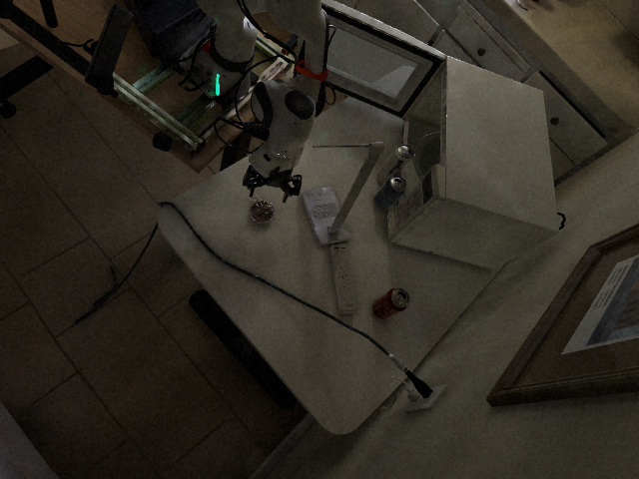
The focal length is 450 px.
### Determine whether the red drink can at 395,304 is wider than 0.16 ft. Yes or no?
yes

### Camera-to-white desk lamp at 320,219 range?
4.5 ft

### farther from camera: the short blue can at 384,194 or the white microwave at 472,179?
the short blue can

